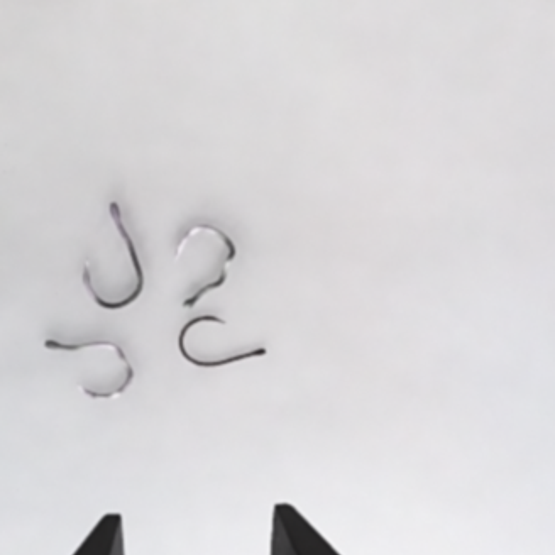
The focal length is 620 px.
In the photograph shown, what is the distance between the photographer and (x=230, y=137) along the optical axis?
186mm

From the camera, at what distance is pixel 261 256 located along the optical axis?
0.200m

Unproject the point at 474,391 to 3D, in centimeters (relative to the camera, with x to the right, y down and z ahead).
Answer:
(6.7, 4.2, 23.0)

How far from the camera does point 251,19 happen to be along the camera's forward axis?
6.95 inches

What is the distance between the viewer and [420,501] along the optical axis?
0.245 m

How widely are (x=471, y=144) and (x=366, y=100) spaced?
3.4 cm

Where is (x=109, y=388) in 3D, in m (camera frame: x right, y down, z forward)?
(-0.060, 0.039, 0.208)

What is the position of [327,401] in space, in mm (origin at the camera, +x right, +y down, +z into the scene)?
(16, 45, 223)

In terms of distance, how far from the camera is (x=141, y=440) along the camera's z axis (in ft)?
0.714

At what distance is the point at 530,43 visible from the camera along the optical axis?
19.1 cm

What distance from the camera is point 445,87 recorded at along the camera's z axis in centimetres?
19.1

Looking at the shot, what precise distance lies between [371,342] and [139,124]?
0.338 ft

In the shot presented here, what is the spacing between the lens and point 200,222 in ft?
0.634

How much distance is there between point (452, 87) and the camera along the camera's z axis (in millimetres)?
191
